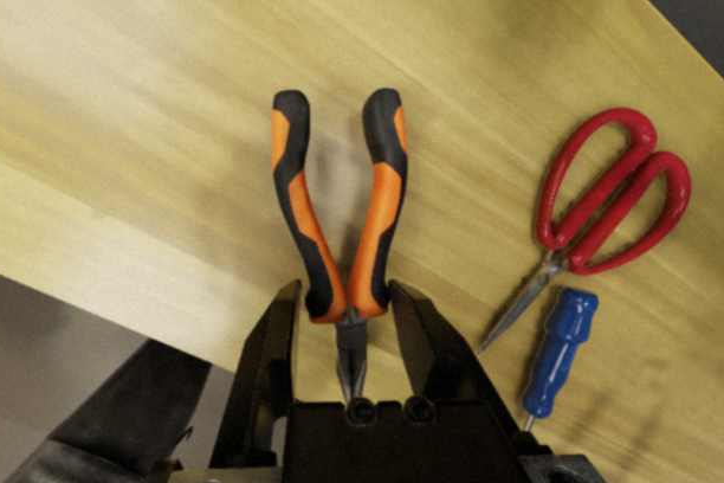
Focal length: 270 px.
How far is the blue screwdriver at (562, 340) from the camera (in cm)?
17.5
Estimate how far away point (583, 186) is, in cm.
16.3
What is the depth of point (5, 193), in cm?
13.2
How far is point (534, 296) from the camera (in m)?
0.17
